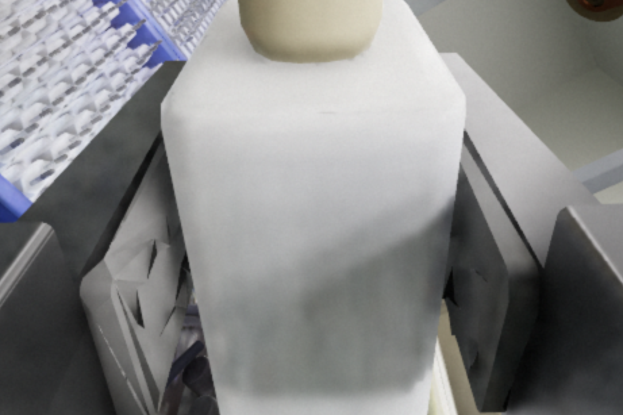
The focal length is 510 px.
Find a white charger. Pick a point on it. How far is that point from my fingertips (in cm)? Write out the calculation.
Where the fingertips would meet: at (313, 115), depth ~ 6.9 cm
White charger: at (269, 242), depth ~ 4.0 cm
Forward = object depth - fingertip depth = 4.0 - 6.9 = -2.9 cm
Right of the fingertips ~ -0.3 cm
Down from the fingertips ~ 1.2 cm
Distance = sqrt(forward**2 + right**2 + down**2) = sqrt((-2.9)**2 + (-0.3)**2 + 1.2**2) = 3.2 cm
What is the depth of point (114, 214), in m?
0.038
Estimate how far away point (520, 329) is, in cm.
3.3
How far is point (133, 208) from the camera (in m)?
0.039
